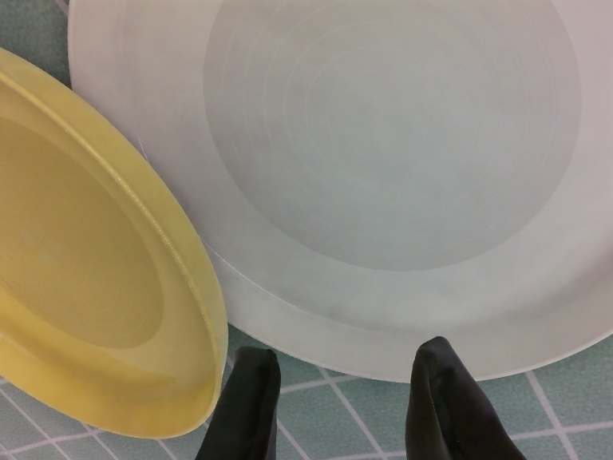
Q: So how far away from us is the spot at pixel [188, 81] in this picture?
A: 7.9 inches
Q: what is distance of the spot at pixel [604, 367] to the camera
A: 8.7 inches
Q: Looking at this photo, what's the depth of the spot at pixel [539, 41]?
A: 6.4 inches
